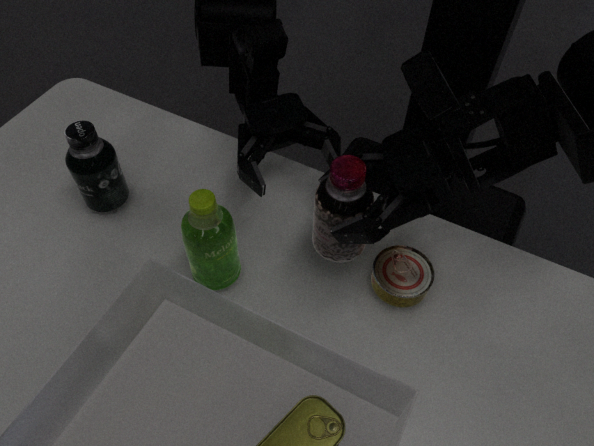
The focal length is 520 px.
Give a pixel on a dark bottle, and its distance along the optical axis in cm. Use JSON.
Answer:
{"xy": [106, 188], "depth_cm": 70.9}

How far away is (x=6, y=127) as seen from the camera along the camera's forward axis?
0.859 metres

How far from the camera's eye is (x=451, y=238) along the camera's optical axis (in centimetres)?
73.1

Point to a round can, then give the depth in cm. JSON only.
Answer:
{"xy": [414, 278], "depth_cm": 65.8}

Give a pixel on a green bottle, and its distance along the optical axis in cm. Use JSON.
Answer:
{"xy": [207, 240], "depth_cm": 58.8}

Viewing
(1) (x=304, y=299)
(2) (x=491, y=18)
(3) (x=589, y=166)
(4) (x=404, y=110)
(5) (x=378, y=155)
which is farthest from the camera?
(4) (x=404, y=110)

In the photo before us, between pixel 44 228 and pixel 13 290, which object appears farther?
pixel 44 228

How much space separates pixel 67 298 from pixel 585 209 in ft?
5.644

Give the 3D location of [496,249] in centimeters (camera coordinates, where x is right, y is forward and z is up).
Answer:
(27.8, 72.1, -3.6)

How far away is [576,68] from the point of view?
0.490 meters

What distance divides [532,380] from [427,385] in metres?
0.125

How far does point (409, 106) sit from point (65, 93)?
2.325 feet

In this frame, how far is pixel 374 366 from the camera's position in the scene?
2.021 feet

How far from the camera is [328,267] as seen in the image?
0.700m

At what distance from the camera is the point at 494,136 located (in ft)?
6.583

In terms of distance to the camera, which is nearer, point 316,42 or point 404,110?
point 404,110

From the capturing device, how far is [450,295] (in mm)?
675

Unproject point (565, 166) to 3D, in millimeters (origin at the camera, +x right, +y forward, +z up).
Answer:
(990, 1911, 207)

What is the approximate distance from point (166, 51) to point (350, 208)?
79.92 inches

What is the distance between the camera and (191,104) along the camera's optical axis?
2094mm
